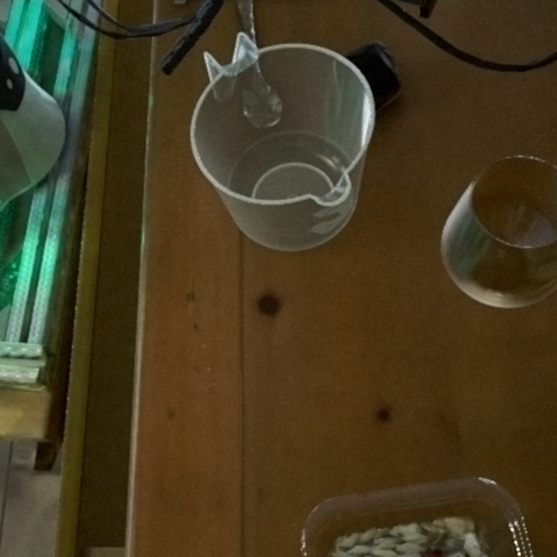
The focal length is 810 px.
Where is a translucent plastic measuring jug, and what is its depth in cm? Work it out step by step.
Pixel: (268, 171)
Edges: (260, 244), (297, 44)
Apparent size = √((297 − 260)² + (244 − 44)²) = 203 px
Physical size ≈ 15.4 cm
Distance = focal length × physical size / apparent size = 810 × 15.4 / 203 = 61.4 cm
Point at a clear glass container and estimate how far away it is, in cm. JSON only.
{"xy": [504, 218], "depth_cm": 62.8}
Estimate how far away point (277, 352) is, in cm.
62.7
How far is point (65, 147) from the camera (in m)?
0.86
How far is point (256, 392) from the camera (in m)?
0.61
